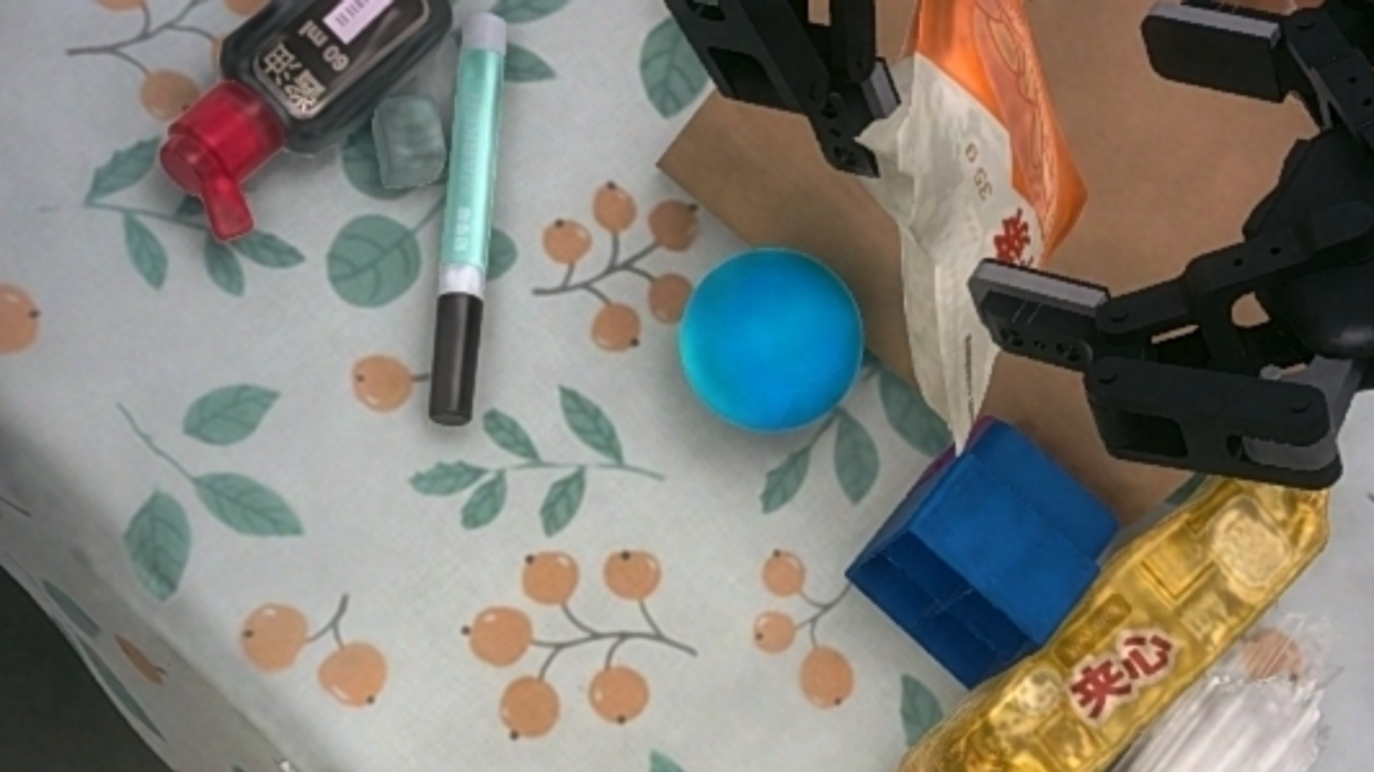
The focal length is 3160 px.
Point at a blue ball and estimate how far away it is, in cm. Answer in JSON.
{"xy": [794, 318], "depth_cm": 105.5}
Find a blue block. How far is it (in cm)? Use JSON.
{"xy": [980, 525], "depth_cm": 105.7}
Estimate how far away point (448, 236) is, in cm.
107.5
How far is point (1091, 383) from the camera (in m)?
0.74
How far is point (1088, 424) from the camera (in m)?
1.07
